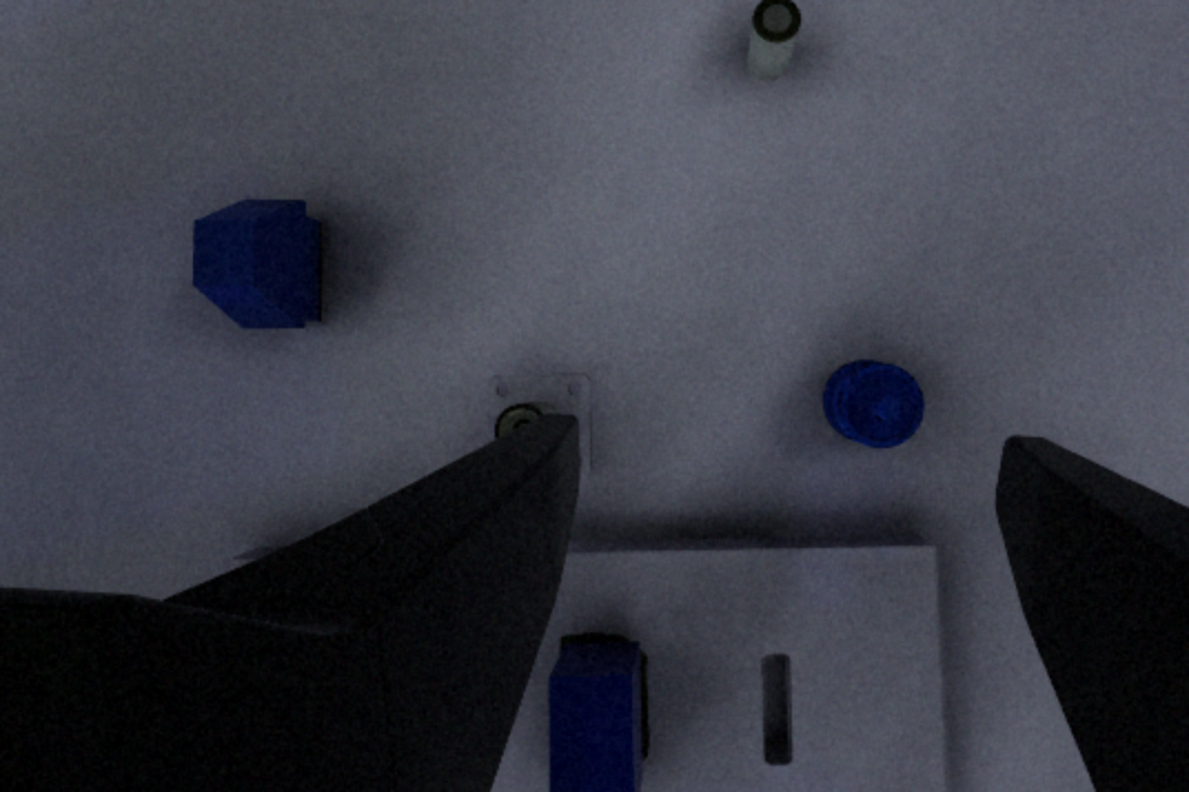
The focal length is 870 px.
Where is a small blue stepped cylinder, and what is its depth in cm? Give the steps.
Position in the image: (879, 393)
Opposite edges: (860, 443), (886, 364)
Size in pixels = sqrt((886 - 860)^2 + (443 - 364)^2) = 83 px
True size ≈ 1.3 cm
Depth = focal length * true size / size in pixels = 870 * 1.3 / 83 = 13.6 cm
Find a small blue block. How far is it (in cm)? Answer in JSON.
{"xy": [251, 276], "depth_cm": 12.8}
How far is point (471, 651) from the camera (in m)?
0.074
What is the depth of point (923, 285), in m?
0.153
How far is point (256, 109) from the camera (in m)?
0.157
